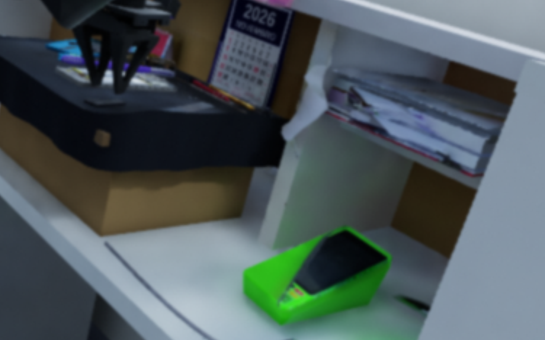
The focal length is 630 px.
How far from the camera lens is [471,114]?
0.695 m

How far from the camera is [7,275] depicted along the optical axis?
55.97 inches

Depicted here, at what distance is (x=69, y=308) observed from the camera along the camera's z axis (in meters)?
1.591

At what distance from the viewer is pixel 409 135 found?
717 millimetres

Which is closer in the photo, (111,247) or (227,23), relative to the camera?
(111,247)

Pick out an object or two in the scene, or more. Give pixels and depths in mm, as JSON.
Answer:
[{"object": "curled white paper", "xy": [310, 105], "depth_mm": 788}, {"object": "black mat", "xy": [50, 98], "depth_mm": 742}, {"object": "green card reader", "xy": [300, 288], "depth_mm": 692}]

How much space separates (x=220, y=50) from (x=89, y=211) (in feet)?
2.052

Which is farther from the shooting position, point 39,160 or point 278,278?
point 39,160

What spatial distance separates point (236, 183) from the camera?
0.891 meters

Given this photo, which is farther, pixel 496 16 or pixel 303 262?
pixel 496 16

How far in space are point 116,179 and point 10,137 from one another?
26.2 centimetres

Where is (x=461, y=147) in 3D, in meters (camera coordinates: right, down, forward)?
(0.205, -0.024, 0.688)

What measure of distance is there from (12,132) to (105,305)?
1.005 meters

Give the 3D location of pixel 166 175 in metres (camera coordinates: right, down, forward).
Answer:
(-0.133, 0.006, 0.790)

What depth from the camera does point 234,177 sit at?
34.80 inches

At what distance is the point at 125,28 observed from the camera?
0.670 m

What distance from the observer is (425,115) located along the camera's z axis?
70.1 centimetres
